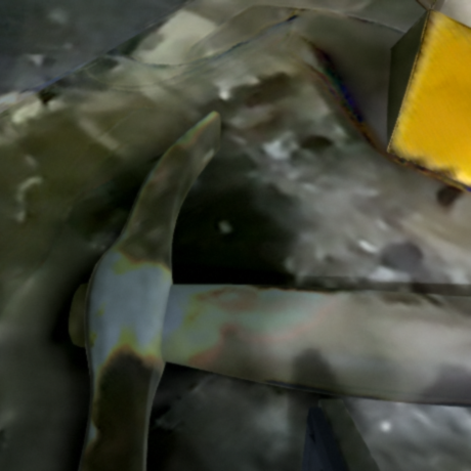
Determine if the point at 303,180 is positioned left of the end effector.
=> No
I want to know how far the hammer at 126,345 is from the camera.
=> The camera is 18.0 cm from the hammer at 126,345.
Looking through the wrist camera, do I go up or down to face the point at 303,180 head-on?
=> It has to go up to point at the point at 303,180.
